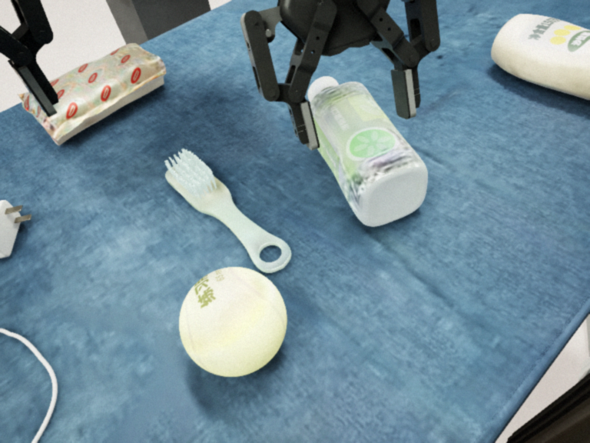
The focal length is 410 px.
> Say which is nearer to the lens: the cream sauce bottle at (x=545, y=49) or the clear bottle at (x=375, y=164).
the clear bottle
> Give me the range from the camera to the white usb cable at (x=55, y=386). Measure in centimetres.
approximately 27.3 cm
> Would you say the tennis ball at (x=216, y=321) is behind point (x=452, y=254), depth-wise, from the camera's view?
no
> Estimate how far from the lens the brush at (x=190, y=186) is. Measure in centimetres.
approximately 35.0 cm
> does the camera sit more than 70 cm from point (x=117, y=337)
no
